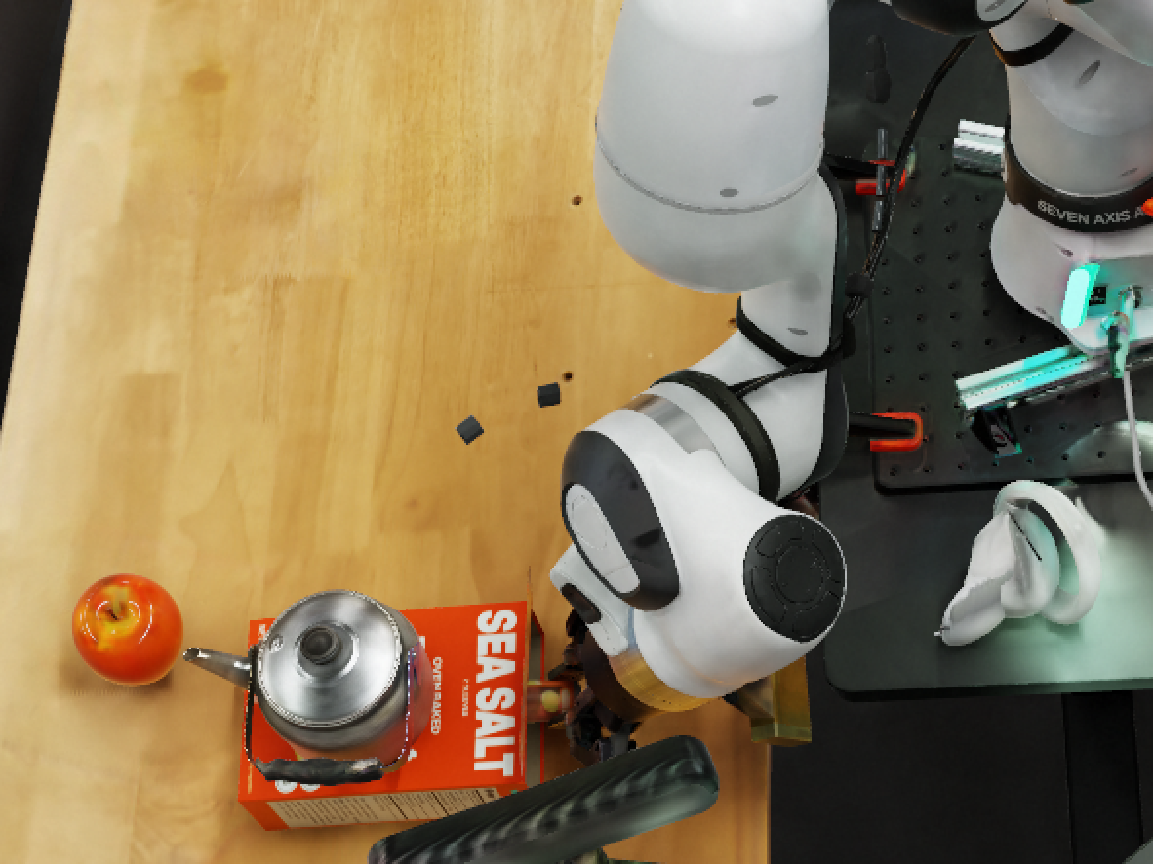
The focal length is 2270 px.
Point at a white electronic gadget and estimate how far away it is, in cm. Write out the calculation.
Position in the image: (1009, 554)
Endpoints: (971, 553), (1092, 604)
Span in the image = √((1092 − 971)² + (604 − 553)²) = 131 px
Real span ≈ 9.1 cm
Depth = focal length × real span ÷ span in the image = 2270 × 9.1 ÷ 131 = 157.7 cm
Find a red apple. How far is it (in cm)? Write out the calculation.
Position in the image: (125, 634)
Endpoints: (127, 573), (127, 684)
Span in the image = 684 − 573 = 111 px
Real span ≈ 7.7 cm
Depth = focal length × real span ÷ span in the image = 2270 × 7.7 ÷ 111 = 157.5 cm
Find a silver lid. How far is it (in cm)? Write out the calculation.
Position in the image: (342, 662)
Endpoints: (277, 709), (382, 604)
Span in the image = √((382 − 277)² + (709 − 604)²) = 148 px
Real span ≈ 9.6 cm
Depth = focal length × real span ÷ span in the image = 2270 × 9.6 ÷ 148 = 147.2 cm
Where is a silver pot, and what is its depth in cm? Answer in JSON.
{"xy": [400, 718], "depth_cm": 147.8}
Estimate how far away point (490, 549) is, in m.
1.647
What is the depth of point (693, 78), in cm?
103.3
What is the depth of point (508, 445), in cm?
168.3
